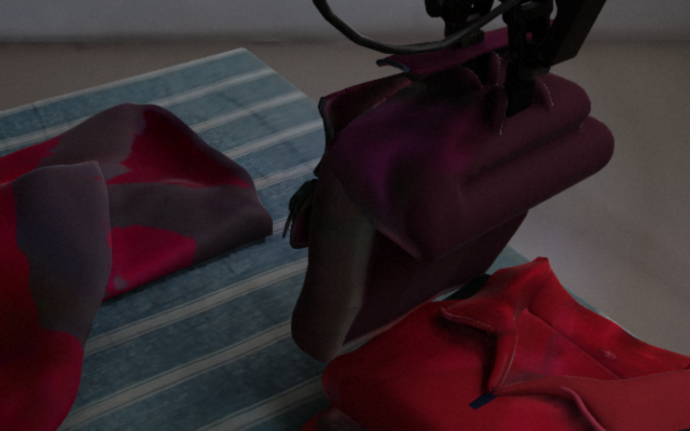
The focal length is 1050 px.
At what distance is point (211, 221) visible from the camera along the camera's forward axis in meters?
1.014

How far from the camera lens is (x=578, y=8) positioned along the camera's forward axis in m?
0.587

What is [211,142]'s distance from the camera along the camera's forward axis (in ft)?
3.987

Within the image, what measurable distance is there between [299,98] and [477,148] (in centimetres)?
68.0

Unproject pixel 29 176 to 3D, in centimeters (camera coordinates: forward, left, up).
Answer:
(101.1, 30.4, 3.8)

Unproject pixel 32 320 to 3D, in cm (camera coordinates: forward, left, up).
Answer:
(88.0, 26.2, -8.8)

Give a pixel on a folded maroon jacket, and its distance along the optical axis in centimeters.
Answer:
(394,191), 64.0 centimeters

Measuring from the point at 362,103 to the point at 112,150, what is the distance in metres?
0.456

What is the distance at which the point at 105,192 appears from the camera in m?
1.024

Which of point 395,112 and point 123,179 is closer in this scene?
point 395,112

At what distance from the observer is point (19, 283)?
0.912 meters

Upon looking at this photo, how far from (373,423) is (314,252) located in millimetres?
138

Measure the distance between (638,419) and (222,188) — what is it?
0.513m

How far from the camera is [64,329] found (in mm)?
883

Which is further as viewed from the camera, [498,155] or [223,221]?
[223,221]

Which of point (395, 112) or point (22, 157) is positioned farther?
point (22, 157)

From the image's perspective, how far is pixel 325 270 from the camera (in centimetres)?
70.7

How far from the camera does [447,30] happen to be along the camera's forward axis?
26.83 inches
